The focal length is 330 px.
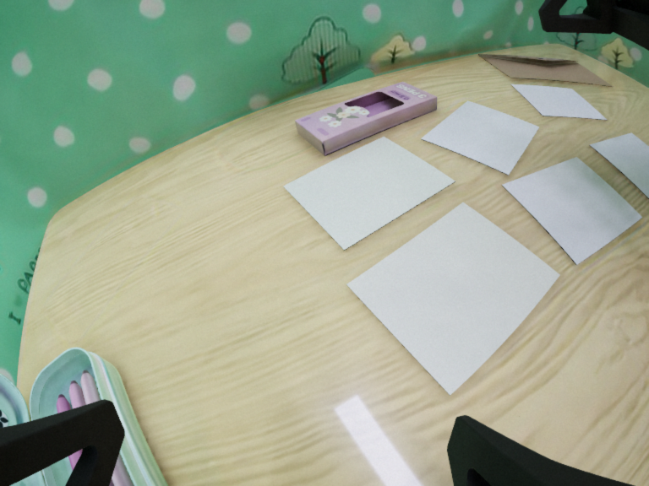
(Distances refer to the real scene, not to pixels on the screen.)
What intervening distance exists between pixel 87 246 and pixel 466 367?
338 millimetres

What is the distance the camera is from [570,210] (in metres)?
0.20

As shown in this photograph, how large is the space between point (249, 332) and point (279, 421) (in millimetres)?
57

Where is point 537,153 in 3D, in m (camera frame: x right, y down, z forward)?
(0.201, -0.085, 0.256)

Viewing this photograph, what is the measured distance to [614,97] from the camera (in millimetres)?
325

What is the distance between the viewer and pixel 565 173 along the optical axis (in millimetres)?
231

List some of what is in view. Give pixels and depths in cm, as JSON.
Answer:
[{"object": "white card", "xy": [587, 224], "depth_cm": 19.3}, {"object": "brown envelope", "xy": [521, 70], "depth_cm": 38.3}, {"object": "light purple pen box", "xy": [356, 121], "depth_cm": 29.1}]

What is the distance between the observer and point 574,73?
0.38 meters

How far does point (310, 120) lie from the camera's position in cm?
30.6

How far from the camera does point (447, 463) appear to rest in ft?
0.40

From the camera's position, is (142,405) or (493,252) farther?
(493,252)

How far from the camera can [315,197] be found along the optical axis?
0.830 feet

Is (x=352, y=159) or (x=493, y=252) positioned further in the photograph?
(x=352, y=159)

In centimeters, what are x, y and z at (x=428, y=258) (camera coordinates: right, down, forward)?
(6.6, 1.0, 19.9)

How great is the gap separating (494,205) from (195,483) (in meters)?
0.27

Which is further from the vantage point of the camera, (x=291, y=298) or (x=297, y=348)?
(x=291, y=298)

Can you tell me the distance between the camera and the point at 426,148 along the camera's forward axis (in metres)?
0.28

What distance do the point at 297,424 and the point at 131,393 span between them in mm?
110
